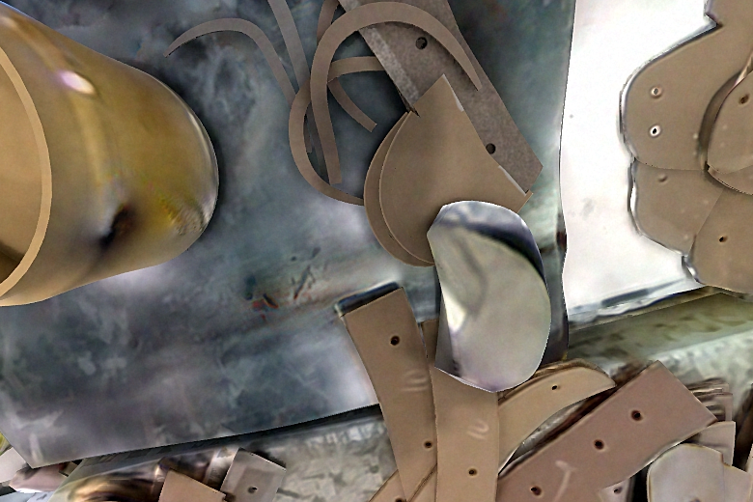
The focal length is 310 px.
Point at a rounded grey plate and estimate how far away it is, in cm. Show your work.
Position in the image: (513, 286)
Edge pixels: (484, 202), (496, 391)
Span in the image = √((496 − 484)² + (391 − 202)²) = 189 px
Physical span ≈ 8.2 cm
Depth = focal length × physical span / span in the image = 310 × 8.2 / 189 = 13.4 cm
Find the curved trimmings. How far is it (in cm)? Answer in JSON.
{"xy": [318, 112], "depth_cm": 13.0}
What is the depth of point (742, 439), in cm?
17.4
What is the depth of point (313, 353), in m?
0.17
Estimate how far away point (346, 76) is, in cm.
13.7
